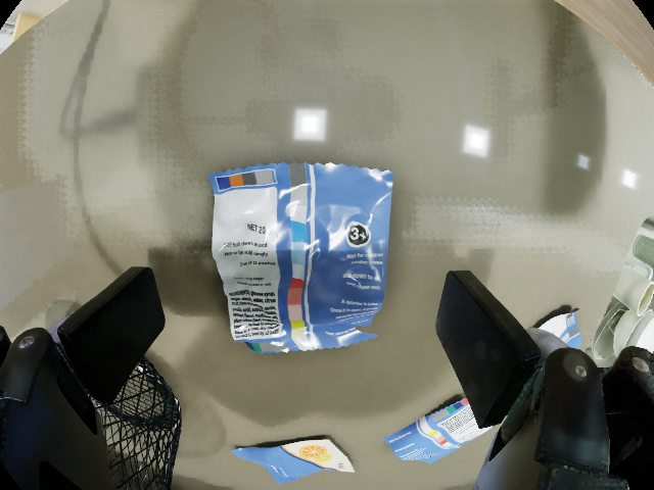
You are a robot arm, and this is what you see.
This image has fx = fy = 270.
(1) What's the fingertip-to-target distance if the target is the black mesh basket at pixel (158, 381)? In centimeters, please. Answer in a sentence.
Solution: Measured at the fingertips, my distance to the black mesh basket at pixel (158, 381) is 13.4 cm.
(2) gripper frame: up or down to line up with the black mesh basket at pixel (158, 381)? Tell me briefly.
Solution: The gripper should go down.
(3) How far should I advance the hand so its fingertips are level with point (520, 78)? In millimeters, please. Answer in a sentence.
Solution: In the pointing direction, the distance still to close between the jaws and point (520, 78) is 23 mm.
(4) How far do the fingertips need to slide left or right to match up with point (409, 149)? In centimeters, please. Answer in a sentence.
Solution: The lateral move that lines the hand up with point (409, 149) is 4.1 cm right.
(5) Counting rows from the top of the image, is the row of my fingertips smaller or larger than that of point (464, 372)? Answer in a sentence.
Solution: The row number is smaller for the fingertips.
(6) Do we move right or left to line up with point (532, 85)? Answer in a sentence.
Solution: With respect to the fingers, point (532, 85) is located on the right.
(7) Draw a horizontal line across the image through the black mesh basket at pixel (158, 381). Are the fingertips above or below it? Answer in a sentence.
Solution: In the image, the fingertips are above the black mesh basket at pixel (158, 381).
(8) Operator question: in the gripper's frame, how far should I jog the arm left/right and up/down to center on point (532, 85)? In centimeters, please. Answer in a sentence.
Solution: It's 10.1 cm right and 7.9 cm up in the gripper's frame.
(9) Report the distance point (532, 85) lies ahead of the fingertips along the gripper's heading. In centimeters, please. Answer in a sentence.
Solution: For the fingertips to be even with point (532, 85), the arm must advance 2.3 cm.
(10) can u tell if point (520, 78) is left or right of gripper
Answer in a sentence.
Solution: To line up with point (520, 78), the gripper must shift right.
